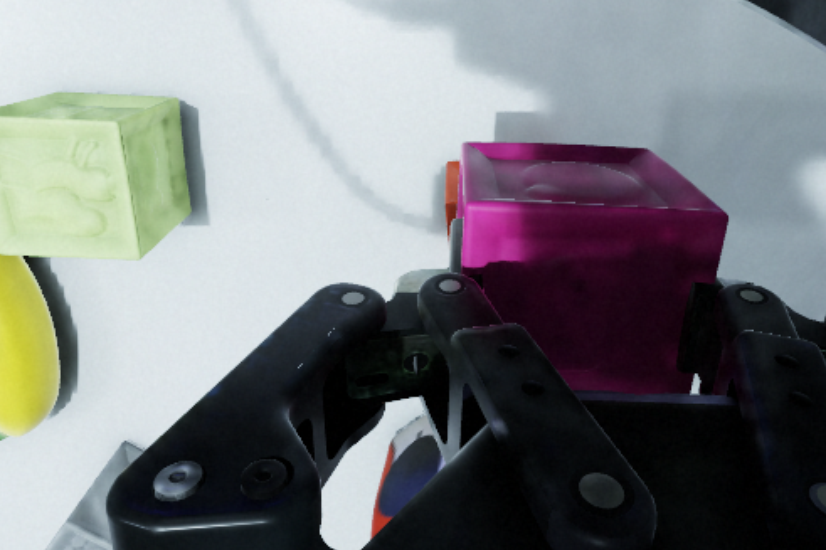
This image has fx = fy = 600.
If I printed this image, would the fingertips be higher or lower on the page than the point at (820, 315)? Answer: The fingertips are higher in the image.
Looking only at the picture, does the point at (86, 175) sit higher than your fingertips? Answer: Yes.
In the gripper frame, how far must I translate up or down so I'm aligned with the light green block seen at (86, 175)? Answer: In the wrist view, the vertical jog that puts the tool tip in line with the light green block seen at (86, 175) is 4 millimeters up.
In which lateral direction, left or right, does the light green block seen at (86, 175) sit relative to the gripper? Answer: The side of the gripper that the light green block seen at (86, 175) is on is the left.
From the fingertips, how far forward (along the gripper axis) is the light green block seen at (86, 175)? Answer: The forward distance from the fingertips along the tool axis to the light green block seen at (86, 175) is 53 millimeters.
